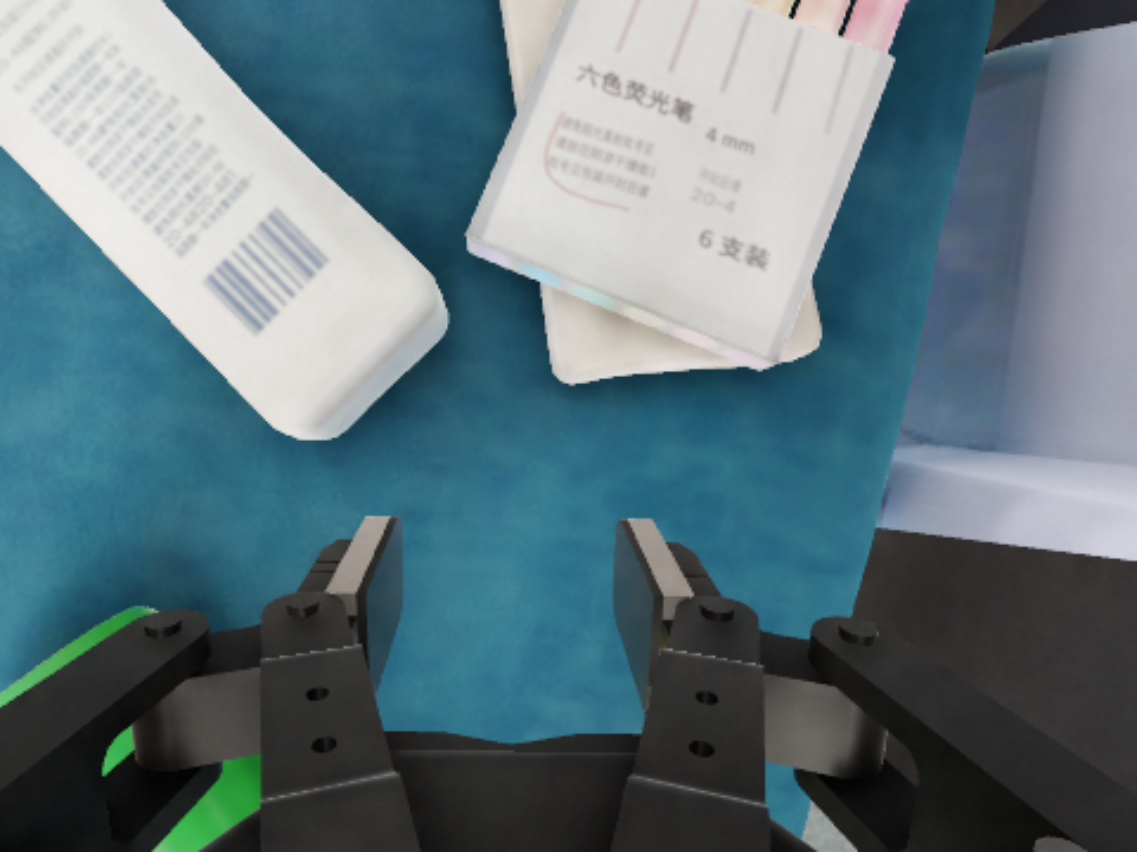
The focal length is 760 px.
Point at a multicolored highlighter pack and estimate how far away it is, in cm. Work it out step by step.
Position in the image: (759, 143)
Edges: (537, 68), (845, 191)
Size in the image = √((845 - 537)² + (191 - 68)²) = 332 px
Real size ≈ 9.3 cm
Depth = focal length × real size / size in the image = 760 × 9.3 / 332 = 21.3 cm
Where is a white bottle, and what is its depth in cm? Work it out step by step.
Position in the image: (325, 306)
Edges: (106, 253), (258, 108)
Size in the image = √((258 - 106)² + (253 - 108)²) = 210 px
Real size ≈ 5.7 cm
Depth = focal length × real size / size in the image = 760 × 5.7 / 210 = 20.6 cm
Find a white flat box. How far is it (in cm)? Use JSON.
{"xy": [583, 337], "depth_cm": 22.6}
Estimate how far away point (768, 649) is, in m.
0.11
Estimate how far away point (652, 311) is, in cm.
21.1
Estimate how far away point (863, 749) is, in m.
0.10
